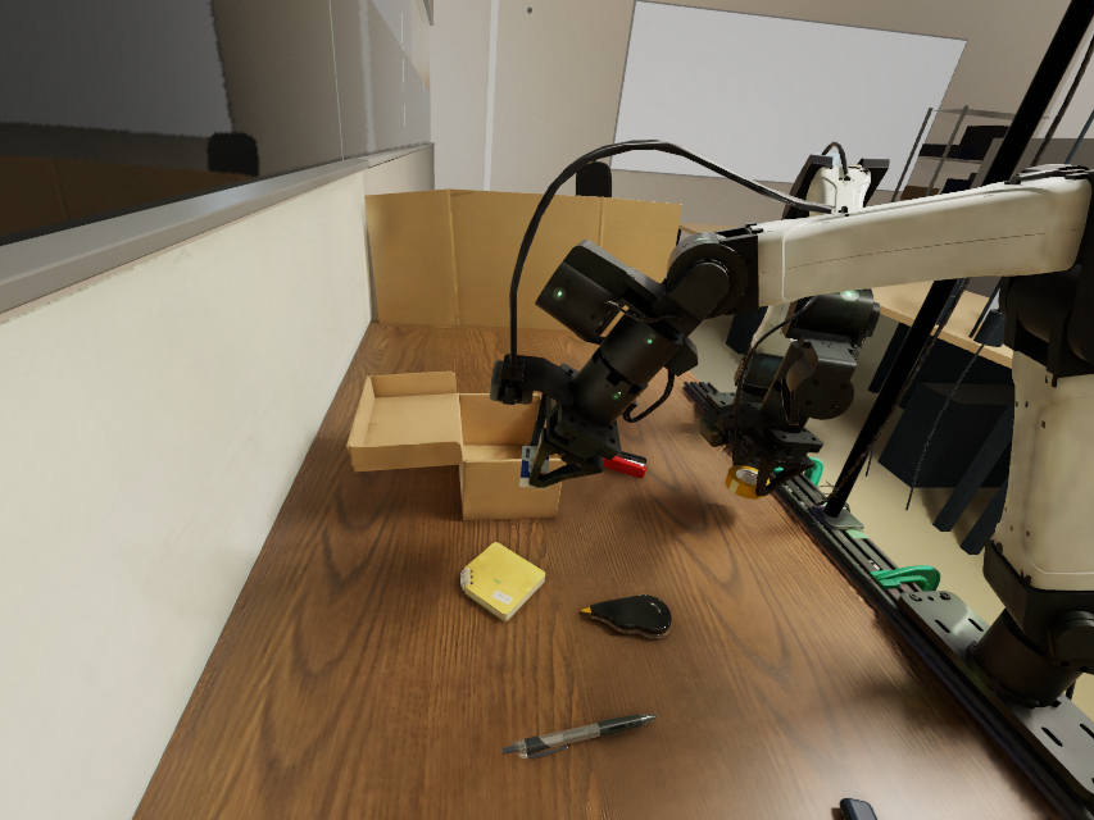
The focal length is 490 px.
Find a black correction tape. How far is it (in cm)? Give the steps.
Position in the image: (640, 607)
Endpoints: (590, 604), (671, 620)
Apparent size = sqrt((671 - 590)^2 + (620 - 604)^2) = 83 px
Actual size ≈ 8.8 cm
Distance from the camera = focal length * actual size / apparent size = 490 * 8.8 / 83 = 52.0 cm
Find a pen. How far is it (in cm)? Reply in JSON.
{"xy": [531, 746], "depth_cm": 41.9}
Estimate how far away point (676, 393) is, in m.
1.08
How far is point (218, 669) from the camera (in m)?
0.47
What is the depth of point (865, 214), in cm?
34.1
